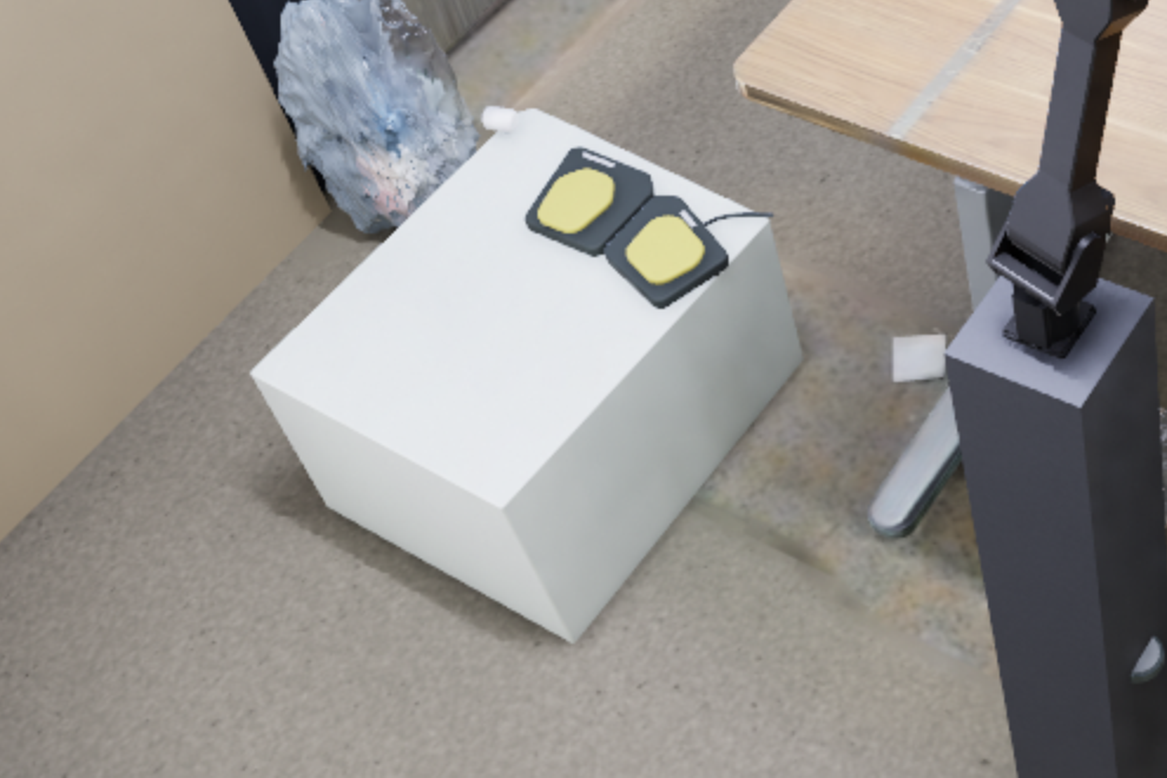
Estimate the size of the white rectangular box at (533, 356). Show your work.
True span ≈ 64.2 cm
Endpoints: (387, 539), (679, 177)
Apparent span = √((679 - 387)² + (539 - 177)²) = 465 px
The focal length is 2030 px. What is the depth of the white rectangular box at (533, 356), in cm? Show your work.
Depth = focal length · true span / apparent span = 2030 · 64.2 / 465 = 280.3 cm
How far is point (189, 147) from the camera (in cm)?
302.8
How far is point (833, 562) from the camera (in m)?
2.750
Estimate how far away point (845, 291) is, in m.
3.074
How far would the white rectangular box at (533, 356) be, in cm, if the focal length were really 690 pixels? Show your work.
Depth = focal length · true span / apparent span = 690 · 64.2 / 465 = 95.3 cm
